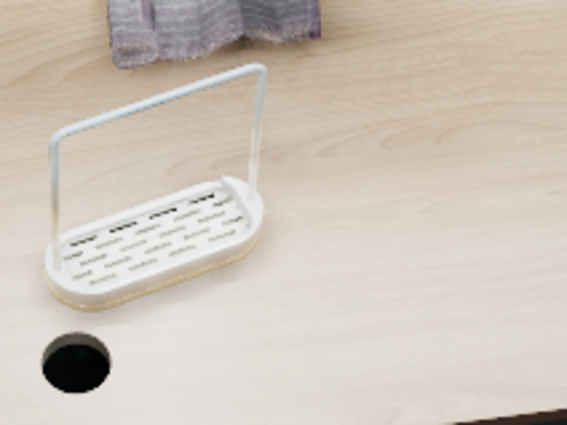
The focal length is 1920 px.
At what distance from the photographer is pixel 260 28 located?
1481 mm

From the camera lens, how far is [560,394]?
1.357m

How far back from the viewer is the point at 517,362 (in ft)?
4.491

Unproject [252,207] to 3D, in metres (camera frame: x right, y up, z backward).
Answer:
(-0.022, 0.004, -1.394)

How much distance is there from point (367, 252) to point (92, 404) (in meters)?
0.237

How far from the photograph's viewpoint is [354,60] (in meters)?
1.508

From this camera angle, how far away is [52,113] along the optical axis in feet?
4.791

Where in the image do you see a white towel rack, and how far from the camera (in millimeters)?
(143, 252), 1382 millimeters

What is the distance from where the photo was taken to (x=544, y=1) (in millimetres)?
1554

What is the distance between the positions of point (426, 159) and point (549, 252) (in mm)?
118

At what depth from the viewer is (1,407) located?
131.9 cm

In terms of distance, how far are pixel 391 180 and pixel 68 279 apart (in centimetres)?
26.3

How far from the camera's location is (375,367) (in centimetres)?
135.8

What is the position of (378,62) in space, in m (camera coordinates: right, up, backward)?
(0.074, 0.117, -1.509)

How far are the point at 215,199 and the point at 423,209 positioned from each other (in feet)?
0.513
